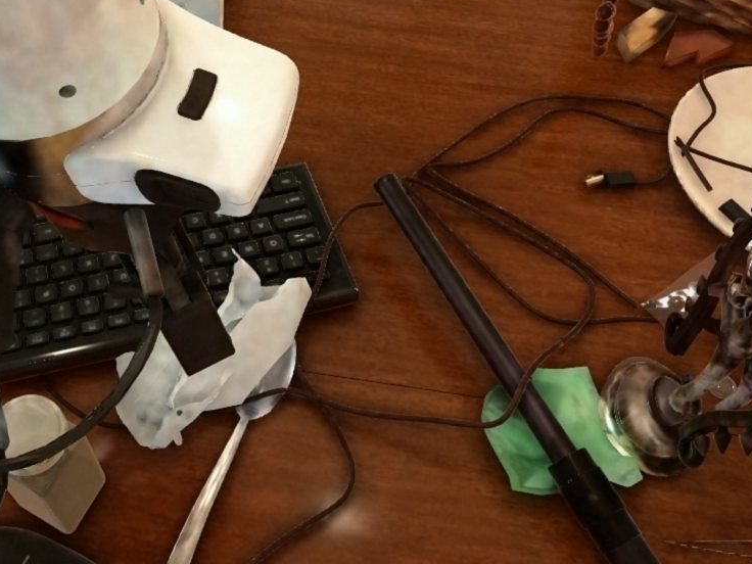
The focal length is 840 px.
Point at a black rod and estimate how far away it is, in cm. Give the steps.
Position in the image: (617, 524)
Opposite edges: (560, 493), (600, 467)
Size in the image = sqrt((600 - 560)^2 + (493 - 467)^2) = 48 px
True size ≈ 2.9 cm
Depth = focal length * true size / size in the image = 840 * 2.9 / 48 = 50.8 cm
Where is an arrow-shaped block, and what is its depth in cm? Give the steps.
Position in the image: (695, 41)
Opposite edges: (668, 49), (734, 46)
Size in the image = sqrt((734 - 668)^2 + (49 - 46)^2) = 66 px
True size ≈ 6.2 cm
Depth = focal length * true size / size in the image = 840 * 6.2 / 66 = 78.9 cm
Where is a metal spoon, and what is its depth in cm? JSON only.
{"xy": [195, 529], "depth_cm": 52.2}
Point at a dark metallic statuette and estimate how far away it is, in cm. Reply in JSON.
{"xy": [656, 414], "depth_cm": 54.4}
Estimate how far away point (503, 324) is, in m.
0.615
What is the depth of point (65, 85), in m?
0.270
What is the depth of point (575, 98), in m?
0.734
